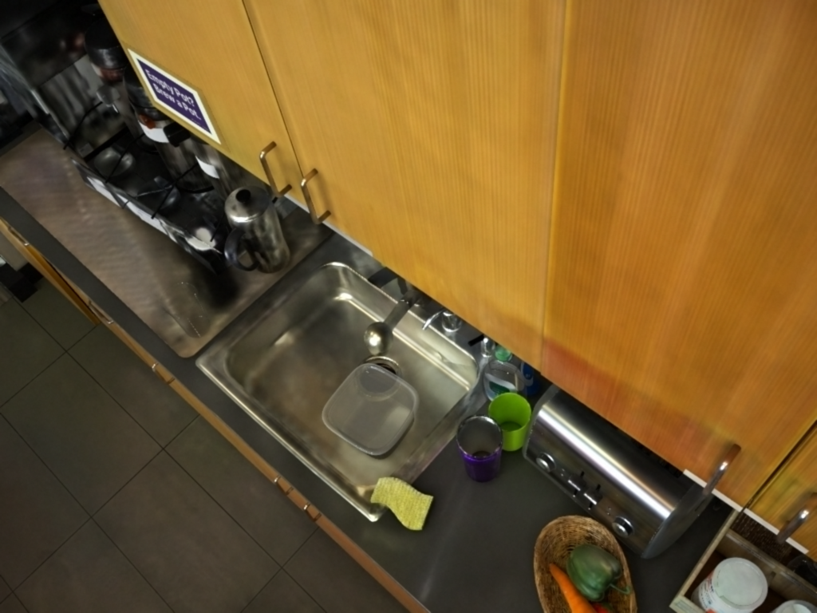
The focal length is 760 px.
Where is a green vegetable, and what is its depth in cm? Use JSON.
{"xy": [597, 567], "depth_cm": 127.4}
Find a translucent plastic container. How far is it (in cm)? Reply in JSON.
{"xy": [374, 430], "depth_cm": 159.0}
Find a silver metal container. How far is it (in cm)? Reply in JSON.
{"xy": [247, 223], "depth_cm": 162.0}
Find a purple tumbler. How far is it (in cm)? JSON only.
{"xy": [481, 458], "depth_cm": 133.7}
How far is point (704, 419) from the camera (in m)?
0.84
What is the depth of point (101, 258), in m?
1.88
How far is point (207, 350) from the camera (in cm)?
170.0
